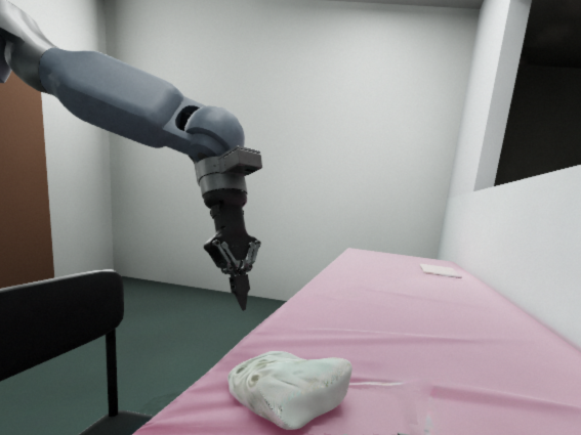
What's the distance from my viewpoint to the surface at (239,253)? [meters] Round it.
0.57 meters.
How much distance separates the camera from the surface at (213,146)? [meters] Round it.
0.59 meters.
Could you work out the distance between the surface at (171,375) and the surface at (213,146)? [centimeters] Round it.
170 centimeters.
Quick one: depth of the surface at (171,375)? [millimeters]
1846 millimeters.
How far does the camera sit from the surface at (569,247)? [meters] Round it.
0.81 meters.
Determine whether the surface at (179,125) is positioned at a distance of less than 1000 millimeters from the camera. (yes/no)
Yes.
